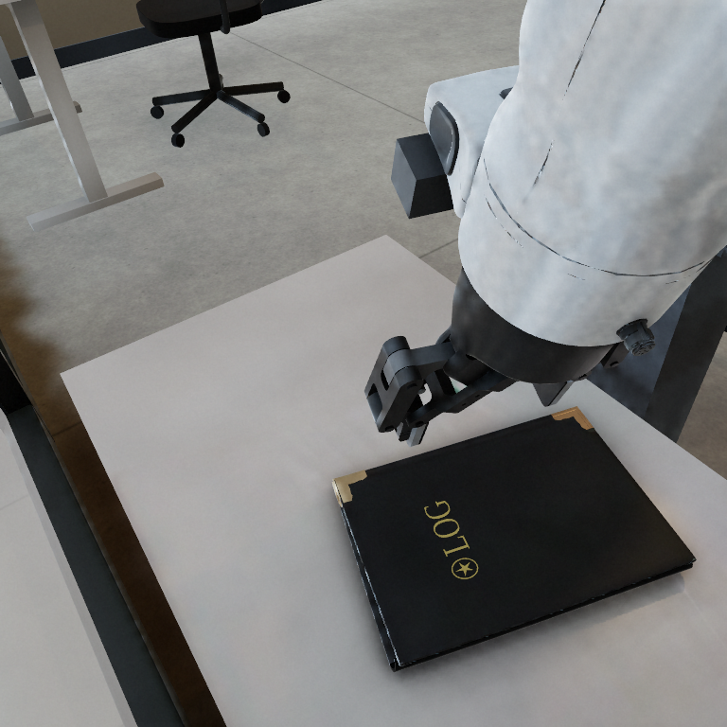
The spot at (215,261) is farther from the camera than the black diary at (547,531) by 163.7 centimetres.
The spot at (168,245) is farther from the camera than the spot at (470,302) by 191.3 centimetres.
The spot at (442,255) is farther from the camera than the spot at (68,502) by 77.8 centimetres.
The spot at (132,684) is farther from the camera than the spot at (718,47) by 86.8 centimetres.
